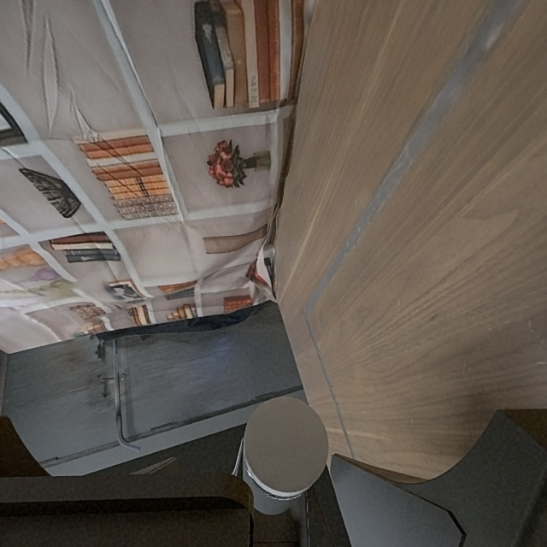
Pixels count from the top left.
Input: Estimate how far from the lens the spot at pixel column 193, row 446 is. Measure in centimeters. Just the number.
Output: 165.1
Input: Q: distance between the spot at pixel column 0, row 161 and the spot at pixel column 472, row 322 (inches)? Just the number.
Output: 24.7
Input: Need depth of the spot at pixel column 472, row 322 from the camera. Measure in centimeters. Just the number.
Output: 23.2
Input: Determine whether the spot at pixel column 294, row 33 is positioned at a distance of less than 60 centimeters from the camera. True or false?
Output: true
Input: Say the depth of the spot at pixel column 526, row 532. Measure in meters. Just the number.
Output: 0.046
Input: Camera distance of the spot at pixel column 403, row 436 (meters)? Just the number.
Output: 0.358
